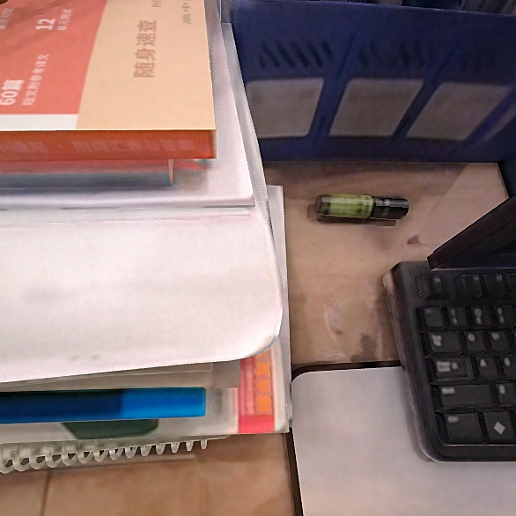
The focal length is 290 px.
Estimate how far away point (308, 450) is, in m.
0.21
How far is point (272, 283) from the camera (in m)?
0.12
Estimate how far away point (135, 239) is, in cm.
12.9
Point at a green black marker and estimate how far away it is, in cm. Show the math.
Pixel: (395, 205)
Edge pixels: (347, 205), (408, 209)
Span in the image = √((408 − 347)² + (209 − 205)²) = 61 px
Actual span ≈ 5.7 cm
Depth = focal length × actual span ÷ span in the image = 290 × 5.7 ÷ 61 = 27.1 cm
